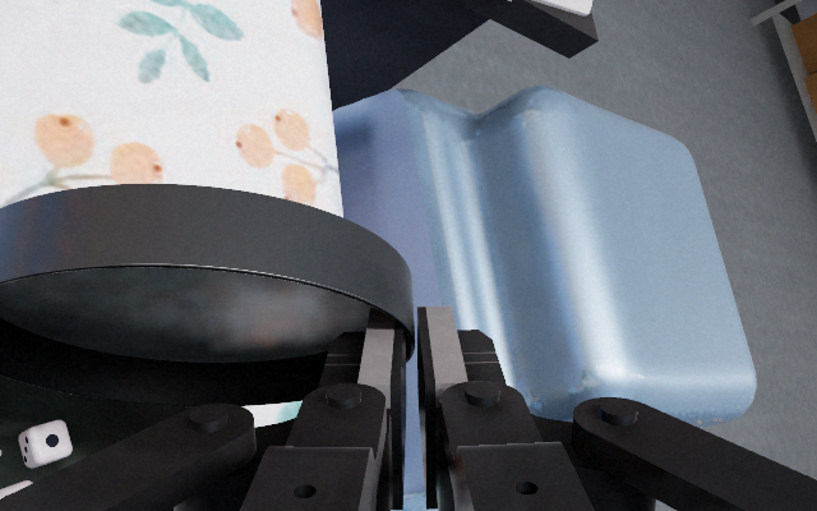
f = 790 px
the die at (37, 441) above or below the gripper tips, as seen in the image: Below
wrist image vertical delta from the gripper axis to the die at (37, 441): Down by 0.06 meters
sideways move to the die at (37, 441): Left by 0.11 meters
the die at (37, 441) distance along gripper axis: 0.07 meters
